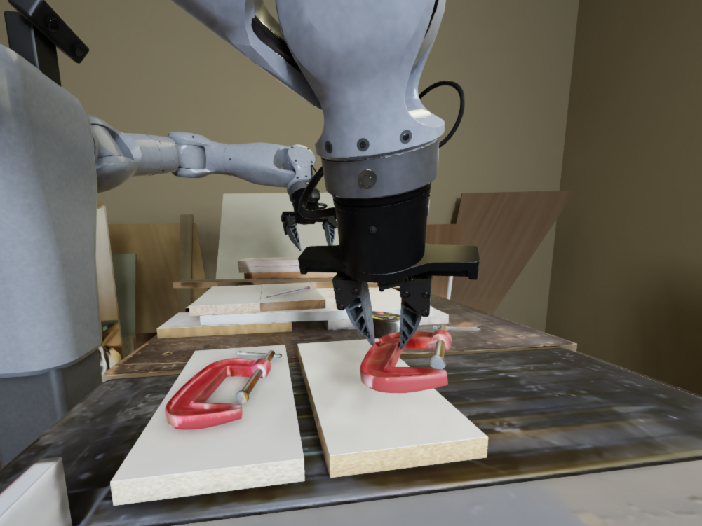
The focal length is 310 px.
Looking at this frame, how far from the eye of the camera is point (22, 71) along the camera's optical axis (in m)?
0.357

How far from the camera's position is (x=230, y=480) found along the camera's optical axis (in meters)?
0.191

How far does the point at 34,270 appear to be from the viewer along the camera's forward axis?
14.35 inches

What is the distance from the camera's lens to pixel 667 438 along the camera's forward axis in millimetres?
285

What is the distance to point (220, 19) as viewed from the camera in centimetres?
14.7

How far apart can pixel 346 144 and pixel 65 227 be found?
472 mm

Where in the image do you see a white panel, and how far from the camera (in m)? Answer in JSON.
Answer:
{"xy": [282, 315], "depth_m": 0.559}

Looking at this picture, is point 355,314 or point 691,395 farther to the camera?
point 691,395

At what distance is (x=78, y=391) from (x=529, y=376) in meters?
0.653

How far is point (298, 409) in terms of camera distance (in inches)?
11.83

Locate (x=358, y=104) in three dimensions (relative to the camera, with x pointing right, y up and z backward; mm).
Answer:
(2, 80, -170)

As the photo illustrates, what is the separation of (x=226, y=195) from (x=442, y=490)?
6.035 ft

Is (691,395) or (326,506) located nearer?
(326,506)

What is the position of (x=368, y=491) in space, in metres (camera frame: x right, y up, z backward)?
(0.010, -0.158, -0.204)

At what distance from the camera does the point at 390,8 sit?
144 millimetres

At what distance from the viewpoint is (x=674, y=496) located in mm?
219

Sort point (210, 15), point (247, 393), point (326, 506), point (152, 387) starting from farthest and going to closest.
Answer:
1. point (152, 387)
2. point (247, 393)
3. point (326, 506)
4. point (210, 15)

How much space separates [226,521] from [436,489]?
5.56 inches
